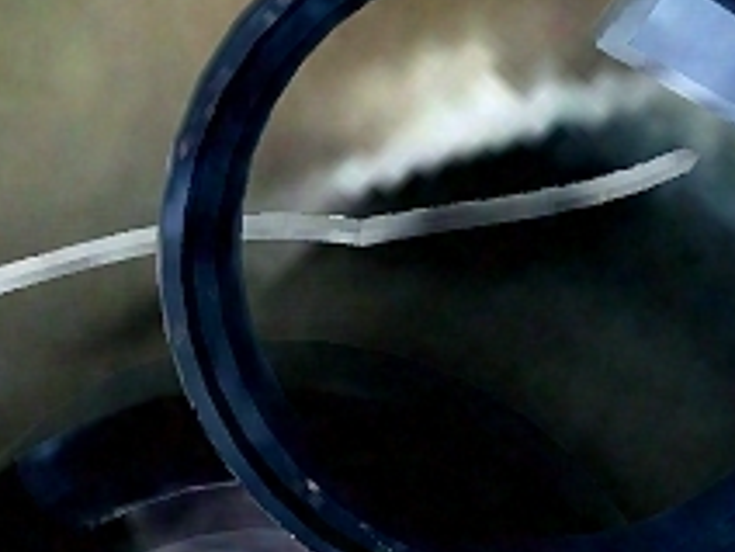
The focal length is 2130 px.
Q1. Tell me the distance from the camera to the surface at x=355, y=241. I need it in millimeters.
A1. 196

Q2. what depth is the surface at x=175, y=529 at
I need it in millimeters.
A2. 193

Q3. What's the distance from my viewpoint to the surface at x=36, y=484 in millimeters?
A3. 189

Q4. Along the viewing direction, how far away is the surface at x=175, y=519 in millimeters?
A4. 193

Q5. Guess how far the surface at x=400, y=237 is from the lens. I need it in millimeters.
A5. 197

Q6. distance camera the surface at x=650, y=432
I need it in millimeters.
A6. 207

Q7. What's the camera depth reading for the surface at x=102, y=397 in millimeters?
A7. 197

